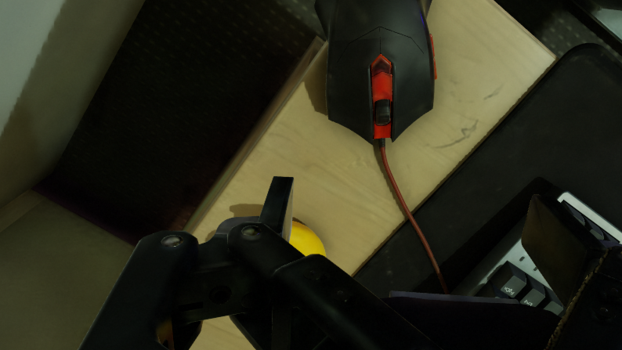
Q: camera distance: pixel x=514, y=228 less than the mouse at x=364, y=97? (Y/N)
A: N
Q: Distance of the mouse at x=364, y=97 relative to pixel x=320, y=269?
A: 17.8 centimetres
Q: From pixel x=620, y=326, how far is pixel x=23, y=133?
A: 99.5 centimetres
